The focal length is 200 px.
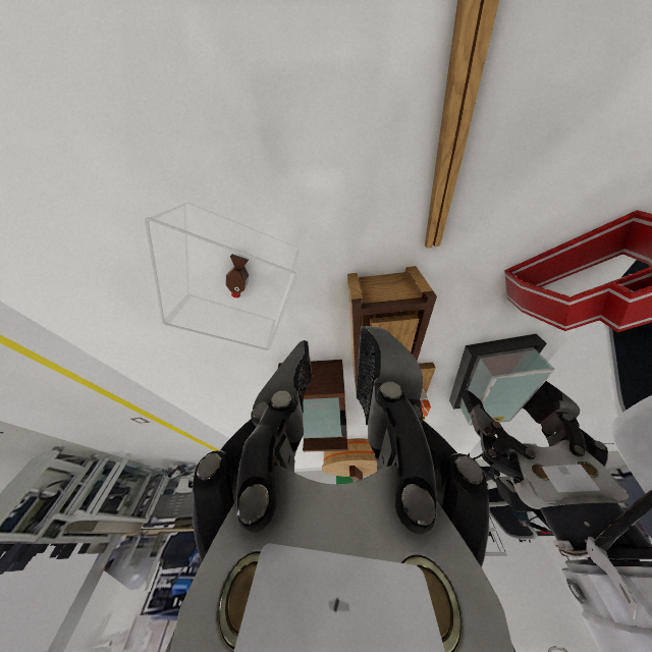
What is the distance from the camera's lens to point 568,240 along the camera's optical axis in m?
0.165

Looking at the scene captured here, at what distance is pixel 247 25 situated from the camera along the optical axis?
0.314 ft

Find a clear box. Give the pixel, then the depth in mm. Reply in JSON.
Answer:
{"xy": [187, 264], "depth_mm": 176}

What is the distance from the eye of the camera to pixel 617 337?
0.436 meters

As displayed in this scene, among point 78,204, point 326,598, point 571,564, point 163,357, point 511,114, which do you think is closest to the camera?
point 326,598

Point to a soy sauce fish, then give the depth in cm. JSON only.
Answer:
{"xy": [235, 282], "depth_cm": 17.4}

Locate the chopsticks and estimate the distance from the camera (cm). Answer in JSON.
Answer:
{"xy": [454, 129], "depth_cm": 11.4}

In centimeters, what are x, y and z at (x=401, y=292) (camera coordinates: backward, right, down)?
(-16.2, 6.1, -2.7)

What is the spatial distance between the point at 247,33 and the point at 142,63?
0.187ft

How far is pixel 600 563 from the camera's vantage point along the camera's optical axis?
0.144m

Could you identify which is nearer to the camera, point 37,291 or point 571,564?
point 571,564

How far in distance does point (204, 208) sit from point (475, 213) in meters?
0.202

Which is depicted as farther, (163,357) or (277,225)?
(163,357)

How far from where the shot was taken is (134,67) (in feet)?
0.342

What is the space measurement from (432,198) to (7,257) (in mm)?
352

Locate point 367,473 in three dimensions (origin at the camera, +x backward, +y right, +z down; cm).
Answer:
(-54.7, 11.2, 40.0)

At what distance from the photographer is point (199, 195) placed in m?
0.143

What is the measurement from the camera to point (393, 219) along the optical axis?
0.154 m

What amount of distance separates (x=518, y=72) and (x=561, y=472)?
0.316 m

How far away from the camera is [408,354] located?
0.278 ft
